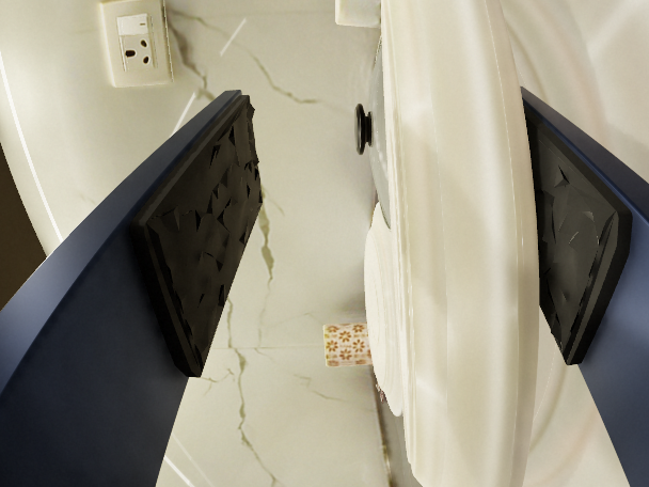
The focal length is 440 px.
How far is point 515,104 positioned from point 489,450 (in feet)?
0.211

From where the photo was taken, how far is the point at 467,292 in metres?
0.081

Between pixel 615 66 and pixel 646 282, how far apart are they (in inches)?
2.87

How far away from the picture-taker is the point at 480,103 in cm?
6.9

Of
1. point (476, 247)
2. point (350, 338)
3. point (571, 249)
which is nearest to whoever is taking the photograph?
point (571, 249)

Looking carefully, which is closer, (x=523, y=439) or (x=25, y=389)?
(x=25, y=389)

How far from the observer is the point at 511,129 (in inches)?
2.38

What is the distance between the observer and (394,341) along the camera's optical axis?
50.9 centimetres

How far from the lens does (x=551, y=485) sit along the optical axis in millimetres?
127

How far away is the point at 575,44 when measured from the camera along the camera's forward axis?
0.094m

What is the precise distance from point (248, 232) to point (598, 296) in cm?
6.3

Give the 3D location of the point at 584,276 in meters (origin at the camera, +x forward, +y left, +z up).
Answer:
(0.049, -0.032, -0.005)

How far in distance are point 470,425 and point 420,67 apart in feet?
0.272

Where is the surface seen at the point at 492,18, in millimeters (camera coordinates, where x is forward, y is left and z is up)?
(63, -27, 37)

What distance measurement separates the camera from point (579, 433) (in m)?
0.106

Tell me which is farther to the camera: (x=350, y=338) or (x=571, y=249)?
(x=350, y=338)

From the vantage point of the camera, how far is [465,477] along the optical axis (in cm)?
9.3

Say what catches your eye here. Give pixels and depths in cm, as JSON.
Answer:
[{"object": "cream plate", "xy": [443, 260], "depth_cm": 9.2}, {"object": "wall socket", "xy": [151, 64], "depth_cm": 53.5}]
